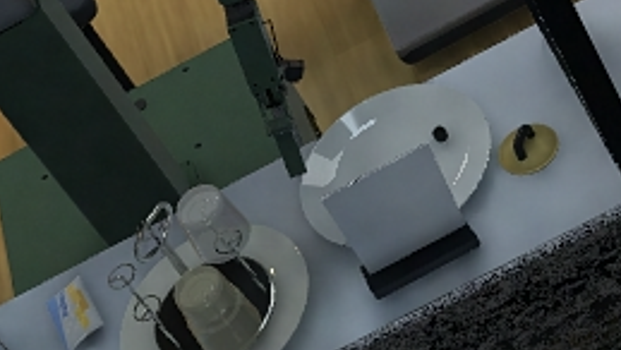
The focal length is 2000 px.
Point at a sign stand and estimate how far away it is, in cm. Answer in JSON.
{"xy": [389, 233], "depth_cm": 254.9}
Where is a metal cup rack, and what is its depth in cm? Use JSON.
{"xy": [178, 334], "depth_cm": 265.5}
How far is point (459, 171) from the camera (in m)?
2.667
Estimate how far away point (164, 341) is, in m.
2.657
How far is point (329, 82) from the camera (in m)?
3.815
